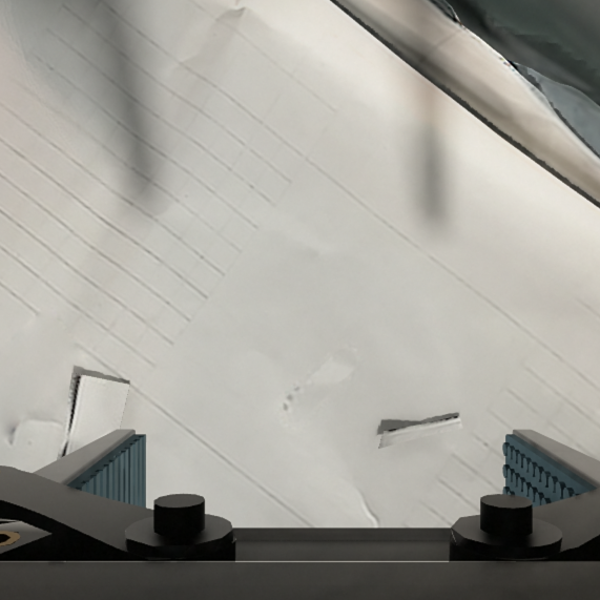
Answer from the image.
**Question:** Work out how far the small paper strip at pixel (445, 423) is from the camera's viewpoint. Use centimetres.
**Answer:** Maybe 24.8 cm.

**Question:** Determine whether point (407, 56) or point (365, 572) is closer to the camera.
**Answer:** Pretty sure it's point (365, 572).

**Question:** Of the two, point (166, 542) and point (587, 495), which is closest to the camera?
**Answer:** Point (166, 542), by the look of it.

